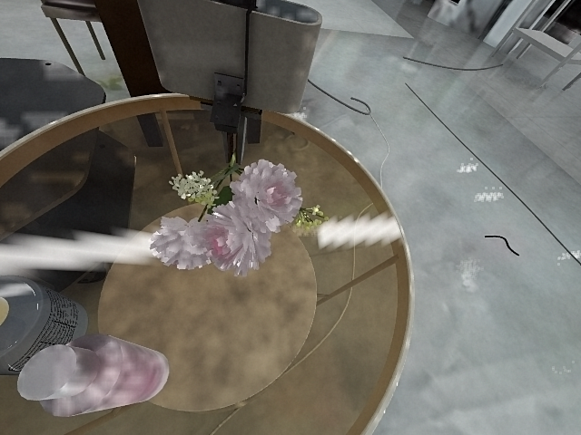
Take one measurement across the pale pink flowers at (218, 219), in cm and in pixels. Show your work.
Actual span ≈ 14.3 cm
Endpoints: (161, 260), (289, 170)
Apparent span = √((289 - 161)² + (260 - 170)²) = 156 px
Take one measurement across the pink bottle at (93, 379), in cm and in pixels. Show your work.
Actual span ≈ 4.4 cm
Endpoints: (84, 335), (100, 410)
Apparent span = √((100 - 84)² + (410 - 335)²) = 77 px
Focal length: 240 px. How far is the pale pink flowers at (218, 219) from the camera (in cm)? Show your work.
Depth = focal length × actual span / apparent span = 240 × 14.3 / 156 = 22.0 cm
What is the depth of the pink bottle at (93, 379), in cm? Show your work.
Depth = focal length × actual span / apparent span = 240 × 4.4 / 77 = 13.7 cm
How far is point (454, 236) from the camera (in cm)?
102.8
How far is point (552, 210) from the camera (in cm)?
124.0
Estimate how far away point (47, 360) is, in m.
0.11
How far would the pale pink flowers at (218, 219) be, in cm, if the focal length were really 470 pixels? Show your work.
Depth = focal length × actual span / apparent span = 470 × 14.3 / 156 = 43.1 cm
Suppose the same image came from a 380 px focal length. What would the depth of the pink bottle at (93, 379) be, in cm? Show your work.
Depth = focal length × actual span / apparent span = 380 × 4.4 / 77 = 21.7 cm
